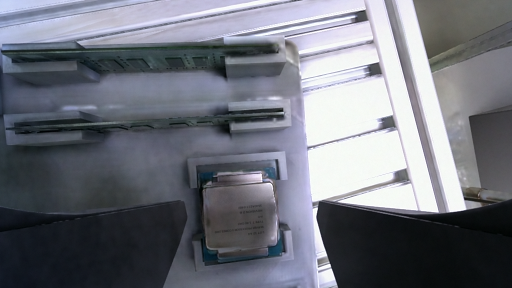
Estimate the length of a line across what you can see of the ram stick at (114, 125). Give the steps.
Actual span: about 13.2 cm
Edge pixels: (21, 131), (281, 116)
Span in pixels = sqrt((281 - 21)^2 + (131 - 116)^2) = 260 px
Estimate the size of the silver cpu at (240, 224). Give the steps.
Actual span: about 5.2 cm
Edge pixels: (236, 170), (243, 260)
Span in pixels = sqrt((243 - 236)^2 + (260 - 170)^2) = 90 px
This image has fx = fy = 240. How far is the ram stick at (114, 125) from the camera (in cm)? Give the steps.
Depth = focal length * actual span / span in pixels = 240 * 13.2 / 260 = 12.2 cm
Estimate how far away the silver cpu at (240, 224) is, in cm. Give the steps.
Depth = focal length * actual span / span in pixels = 240 * 5.2 / 90 = 13.9 cm
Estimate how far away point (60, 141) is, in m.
0.12
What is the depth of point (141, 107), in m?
0.15
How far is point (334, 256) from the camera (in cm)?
9.2
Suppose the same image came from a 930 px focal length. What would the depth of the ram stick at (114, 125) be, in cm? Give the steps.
Depth = focal length * actual span / span in pixels = 930 * 13.2 / 260 = 47.2 cm
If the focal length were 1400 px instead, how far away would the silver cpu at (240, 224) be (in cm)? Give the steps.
Depth = focal length * actual span / span in pixels = 1400 * 5.2 / 90 = 80.9 cm
